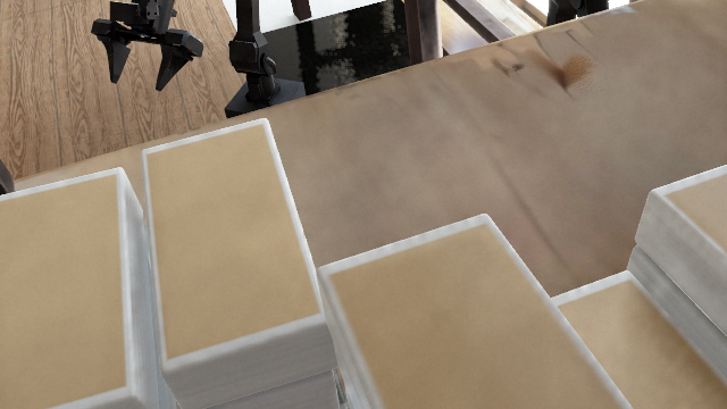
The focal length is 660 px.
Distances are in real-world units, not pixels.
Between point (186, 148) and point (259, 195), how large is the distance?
0.08 metres

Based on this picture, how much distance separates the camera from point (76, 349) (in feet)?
1.17

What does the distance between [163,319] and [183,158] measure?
0.431 feet

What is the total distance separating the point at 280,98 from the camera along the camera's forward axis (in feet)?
5.04

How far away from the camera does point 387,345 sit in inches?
10.72

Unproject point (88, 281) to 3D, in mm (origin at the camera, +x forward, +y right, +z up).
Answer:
(390, -162, -45)

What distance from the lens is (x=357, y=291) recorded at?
29.6 centimetres

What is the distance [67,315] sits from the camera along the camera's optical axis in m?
0.37

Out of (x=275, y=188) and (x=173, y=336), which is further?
(x=275, y=188)

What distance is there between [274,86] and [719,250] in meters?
1.28

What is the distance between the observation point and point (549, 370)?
0.26 metres

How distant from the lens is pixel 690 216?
0.37m

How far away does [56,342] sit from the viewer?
0.36 metres

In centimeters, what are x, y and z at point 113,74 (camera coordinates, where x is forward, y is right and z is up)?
(111.3, -42.2, 21.9)

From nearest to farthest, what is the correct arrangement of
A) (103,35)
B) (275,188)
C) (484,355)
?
(484,355) < (275,188) < (103,35)

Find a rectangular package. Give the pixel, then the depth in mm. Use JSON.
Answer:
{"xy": [208, 311], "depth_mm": 361}

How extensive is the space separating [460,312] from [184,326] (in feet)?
0.52

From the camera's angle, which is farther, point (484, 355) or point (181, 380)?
point (181, 380)
